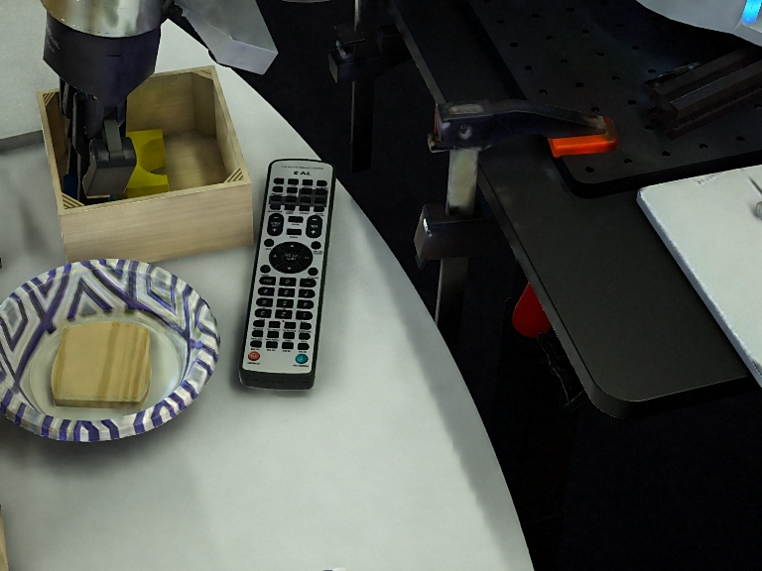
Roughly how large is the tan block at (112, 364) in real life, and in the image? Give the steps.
True size ≈ 6.4 cm
Edge pixels: (52, 363), (150, 366)
Size in pixels = sqrt((150 - 52)^2 + (366 - 363)^2) = 98 px
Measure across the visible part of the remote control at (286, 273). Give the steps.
True size ≈ 5.0 cm
Edge pixels: (253, 270), (325, 278)
Size in pixels = sqrt((325 - 253)^2 + (278 - 270)^2) = 72 px
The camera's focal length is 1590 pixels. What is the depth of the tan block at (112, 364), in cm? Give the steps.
Depth = focal length * true size / size in pixels = 1590 * 6.4 / 98 = 103.8 cm
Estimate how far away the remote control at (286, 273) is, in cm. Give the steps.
Depth = focal length * true size / size in pixels = 1590 * 5.0 / 72 = 110.4 cm
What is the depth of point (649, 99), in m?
1.012
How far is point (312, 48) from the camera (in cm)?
247.0
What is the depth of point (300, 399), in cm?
104.2
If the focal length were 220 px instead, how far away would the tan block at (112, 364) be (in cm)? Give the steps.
Depth = focal length * true size / size in pixels = 220 * 6.4 / 98 = 14.4 cm
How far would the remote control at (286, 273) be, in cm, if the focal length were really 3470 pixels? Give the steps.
Depth = focal length * true size / size in pixels = 3470 * 5.0 / 72 = 241.0 cm
